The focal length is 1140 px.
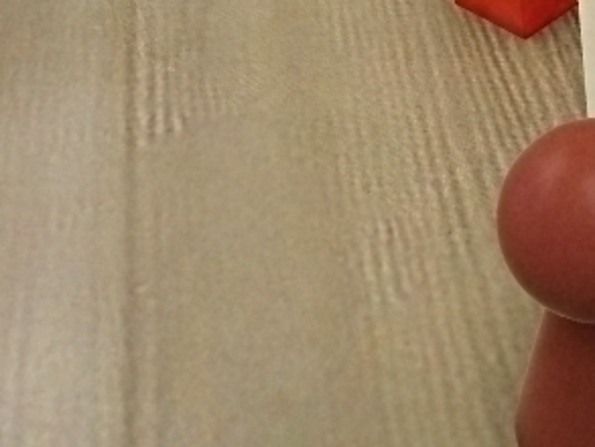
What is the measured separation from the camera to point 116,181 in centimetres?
29.9

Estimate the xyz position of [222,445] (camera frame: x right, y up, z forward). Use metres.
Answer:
(-0.015, -0.044, 0.234)

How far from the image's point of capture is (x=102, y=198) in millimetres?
296

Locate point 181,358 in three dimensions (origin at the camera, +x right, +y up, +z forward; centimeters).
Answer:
(-2.4, -2.9, 25.2)

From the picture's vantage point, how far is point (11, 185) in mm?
308

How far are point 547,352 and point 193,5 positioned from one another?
19.4 cm

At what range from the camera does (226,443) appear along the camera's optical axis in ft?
0.767

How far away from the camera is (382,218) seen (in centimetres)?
26.7

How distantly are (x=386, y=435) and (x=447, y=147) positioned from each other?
0.082 metres

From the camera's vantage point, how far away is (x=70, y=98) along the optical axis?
0.329 metres

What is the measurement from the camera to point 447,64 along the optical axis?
302mm

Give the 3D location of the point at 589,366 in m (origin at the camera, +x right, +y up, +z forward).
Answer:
(0.048, -0.024, 0.186)

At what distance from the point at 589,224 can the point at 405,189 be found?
113 millimetres

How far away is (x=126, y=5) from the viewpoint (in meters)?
0.358

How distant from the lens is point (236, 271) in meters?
0.267
